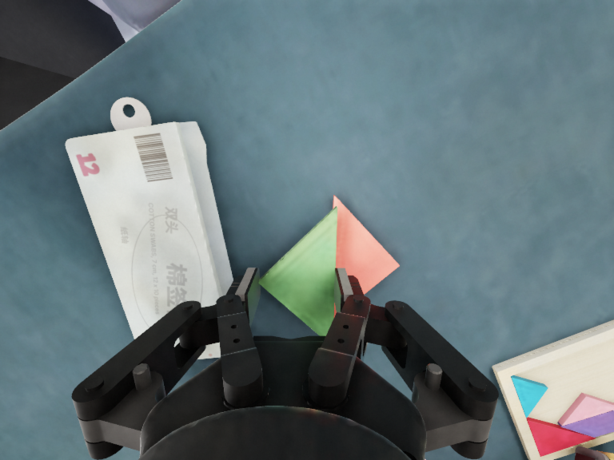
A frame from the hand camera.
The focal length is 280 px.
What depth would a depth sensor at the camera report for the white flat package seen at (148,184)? about 18.6 cm
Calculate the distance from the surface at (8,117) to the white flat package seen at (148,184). about 29.7 cm
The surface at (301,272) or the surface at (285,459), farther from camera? the surface at (301,272)
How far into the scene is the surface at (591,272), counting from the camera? about 21.4 cm
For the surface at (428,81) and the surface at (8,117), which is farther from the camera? the surface at (8,117)
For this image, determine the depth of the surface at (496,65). about 17.4 cm
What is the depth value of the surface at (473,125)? about 18.4 cm
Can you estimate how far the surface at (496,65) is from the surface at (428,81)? about 4.2 cm
